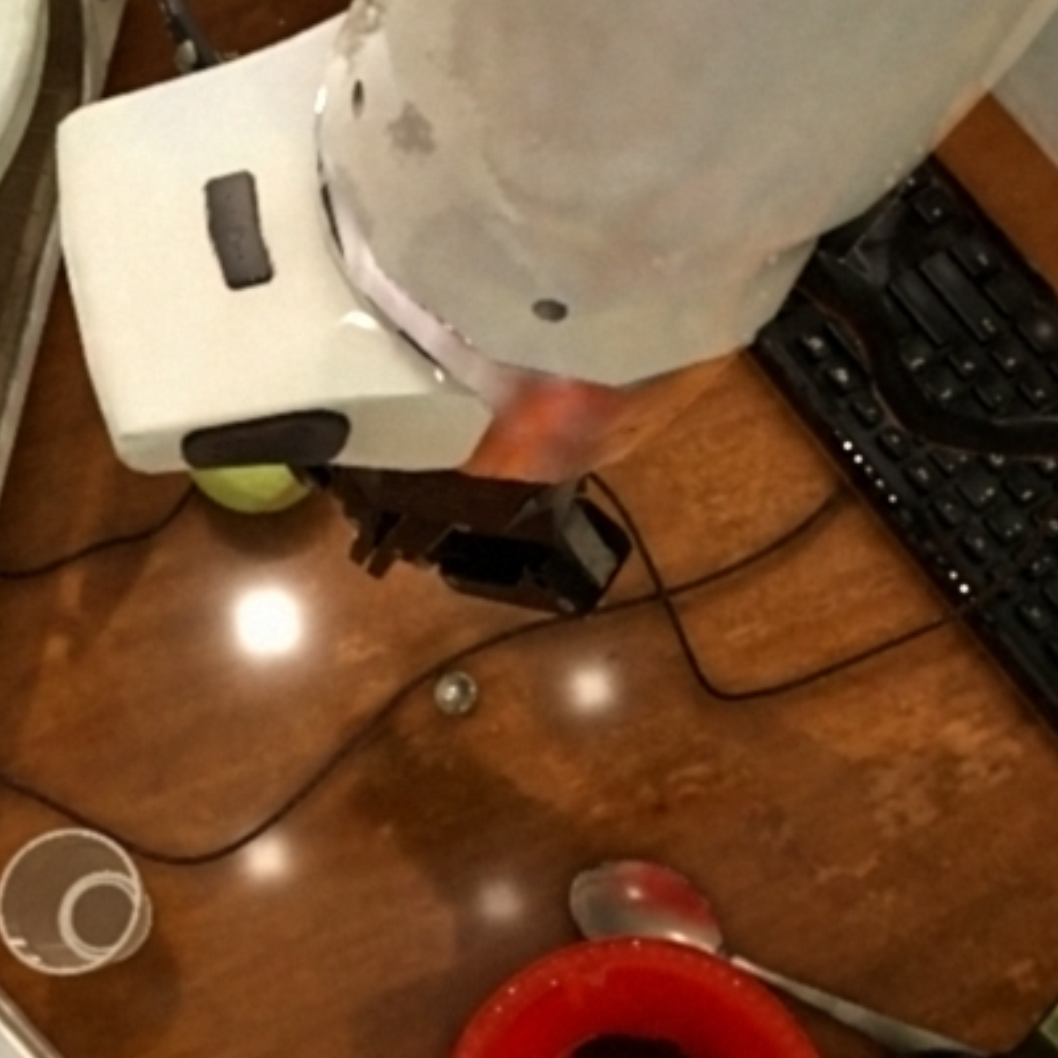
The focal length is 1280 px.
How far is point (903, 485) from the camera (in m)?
0.56
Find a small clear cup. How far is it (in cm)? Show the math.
Position in the image: (48, 905)
Edge pixels: (74, 831), (74, 973)
Apparent size = 973 - 831 = 142 px
True size: about 5.6 cm
Depth = focal length * true size / apparent size = 1280 * 5.6 / 142 = 50.5 cm
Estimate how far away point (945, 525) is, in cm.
55.5
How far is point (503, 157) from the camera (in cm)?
16.3
